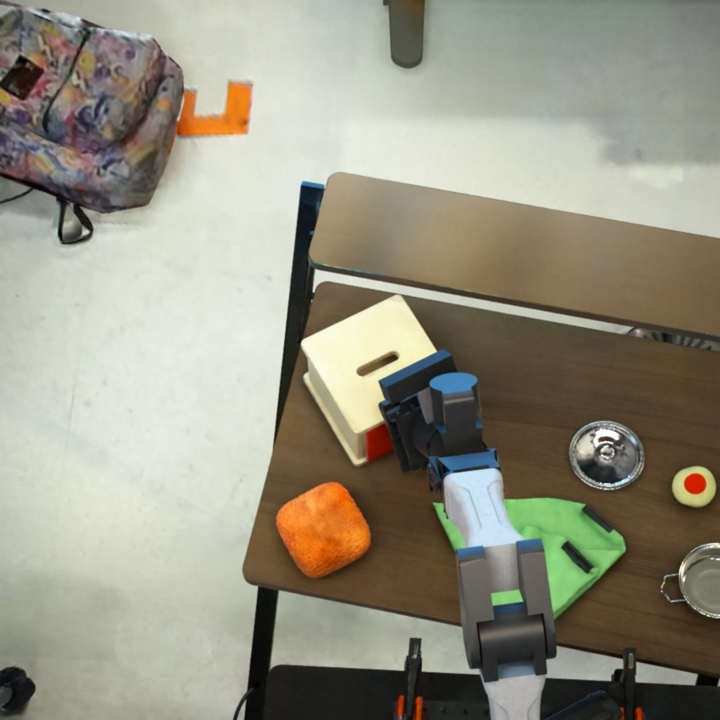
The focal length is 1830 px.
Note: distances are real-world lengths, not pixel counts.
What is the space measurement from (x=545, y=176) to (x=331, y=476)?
1.24 m

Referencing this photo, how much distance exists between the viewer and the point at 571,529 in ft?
7.68

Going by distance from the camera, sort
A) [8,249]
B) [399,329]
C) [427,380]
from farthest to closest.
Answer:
1. [8,249]
2. [399,329]
3. [427,380]

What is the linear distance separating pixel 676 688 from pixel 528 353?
0.49 m

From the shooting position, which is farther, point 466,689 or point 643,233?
point 643,233

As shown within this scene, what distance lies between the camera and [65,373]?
327.0 centimetres

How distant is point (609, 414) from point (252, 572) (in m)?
0.52

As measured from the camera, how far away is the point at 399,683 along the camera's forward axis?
224.9 centimetres

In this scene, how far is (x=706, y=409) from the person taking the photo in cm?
242.5

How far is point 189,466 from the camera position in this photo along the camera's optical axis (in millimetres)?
3180

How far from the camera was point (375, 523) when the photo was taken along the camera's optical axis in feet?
7.72

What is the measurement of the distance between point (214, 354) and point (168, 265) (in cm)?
20.8

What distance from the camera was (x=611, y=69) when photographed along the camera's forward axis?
3562 millimetres

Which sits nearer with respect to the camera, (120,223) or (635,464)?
(635,464)

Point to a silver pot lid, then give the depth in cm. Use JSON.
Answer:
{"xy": [604, 444], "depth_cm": 239.8}

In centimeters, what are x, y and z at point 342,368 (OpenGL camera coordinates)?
(-2.2, -1.1, -233.2)

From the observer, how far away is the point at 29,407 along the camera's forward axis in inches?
127.54

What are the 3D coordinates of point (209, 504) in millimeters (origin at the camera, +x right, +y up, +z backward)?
(-259, -248, -3145)
